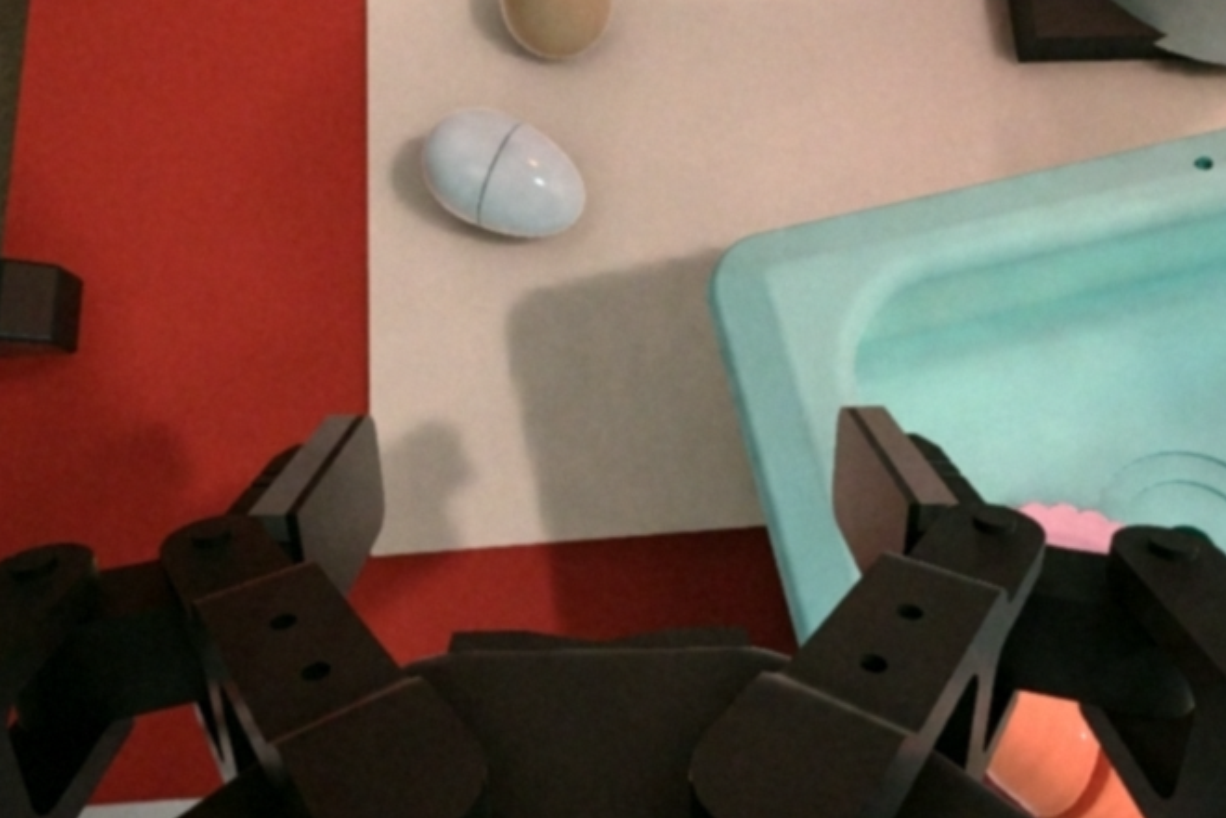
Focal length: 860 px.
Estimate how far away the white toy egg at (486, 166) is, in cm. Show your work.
Actual size ≈ 5.9 cm
Edge pixels: (427, 137), (580, 213)
Size in pixels = √((580 - 427)² + (213 - 137)²) = 171 px
Distance = focal length × actual size / size in pixels = 860 × 5.9 / 171 = 29.7 cm
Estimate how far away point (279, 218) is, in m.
0.33
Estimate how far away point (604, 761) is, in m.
0.07
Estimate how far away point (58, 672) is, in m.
0.10
